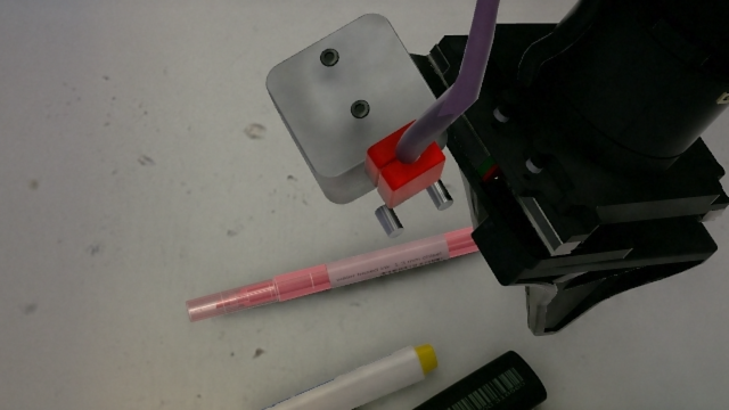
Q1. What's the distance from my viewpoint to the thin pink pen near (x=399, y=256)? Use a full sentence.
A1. The camera is separated from the thin pink pen near (x=399, y=256) by 82.8 cm.

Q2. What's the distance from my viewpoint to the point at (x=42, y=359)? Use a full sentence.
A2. The camera is separated from the point at (x=42, y=359) by 82.7 cm.

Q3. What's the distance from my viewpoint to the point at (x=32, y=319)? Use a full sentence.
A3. The camera is separated from the point at (x=32, y=319) by 83.5 cm.

